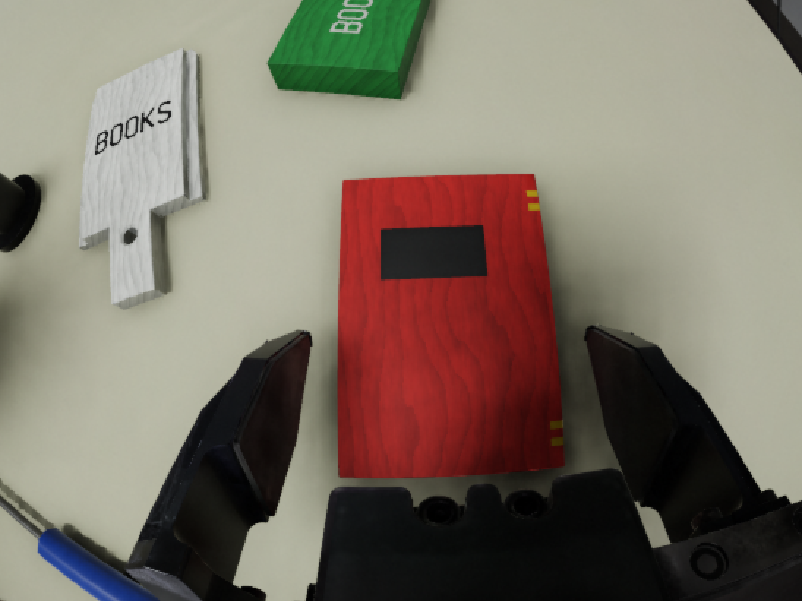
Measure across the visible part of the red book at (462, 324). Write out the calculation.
Physical span ≈ 6.6 cm
Opposite edges: (338, 329), (554, 322)
Apparent span = √((554 − 338)² + (329 − 322)²) = 216 px
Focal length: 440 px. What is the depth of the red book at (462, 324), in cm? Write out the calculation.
Depth = focal length × physical span ÷ apparent span = 440 × 6.6 ÷ 216 = 13.4 cm
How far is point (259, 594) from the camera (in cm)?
6.4
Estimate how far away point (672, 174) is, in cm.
16.4
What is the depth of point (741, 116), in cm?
17.5
